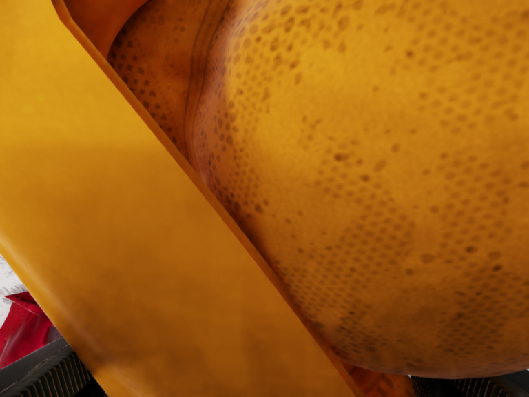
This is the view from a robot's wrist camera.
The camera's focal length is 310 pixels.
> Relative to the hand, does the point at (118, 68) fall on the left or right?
left
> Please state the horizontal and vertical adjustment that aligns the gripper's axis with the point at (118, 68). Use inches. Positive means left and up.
[1.7, 2.9]
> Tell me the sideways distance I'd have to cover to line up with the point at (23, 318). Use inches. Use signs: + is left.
12.2
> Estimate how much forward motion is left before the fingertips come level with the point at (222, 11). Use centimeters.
1.3
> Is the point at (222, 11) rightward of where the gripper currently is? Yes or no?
no
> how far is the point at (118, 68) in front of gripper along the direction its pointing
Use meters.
0.022
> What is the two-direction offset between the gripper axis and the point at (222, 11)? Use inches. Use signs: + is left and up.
[0.5, 3.4]
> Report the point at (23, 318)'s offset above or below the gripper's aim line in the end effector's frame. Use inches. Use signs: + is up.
-8.3
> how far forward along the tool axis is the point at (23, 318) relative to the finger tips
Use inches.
8.9
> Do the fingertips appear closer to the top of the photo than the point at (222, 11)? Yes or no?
no
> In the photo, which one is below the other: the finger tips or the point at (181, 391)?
the point at (181, 391)
